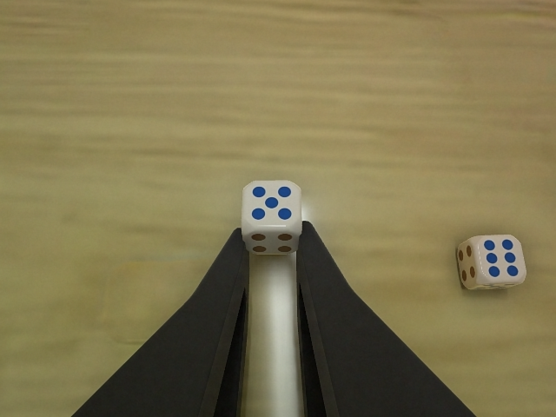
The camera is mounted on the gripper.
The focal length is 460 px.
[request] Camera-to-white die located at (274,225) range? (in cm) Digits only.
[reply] 10.2
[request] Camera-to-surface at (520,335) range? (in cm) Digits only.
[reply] 13.4
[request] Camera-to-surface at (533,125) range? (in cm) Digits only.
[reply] 15.5
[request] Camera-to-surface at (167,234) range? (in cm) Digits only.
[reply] 14.4
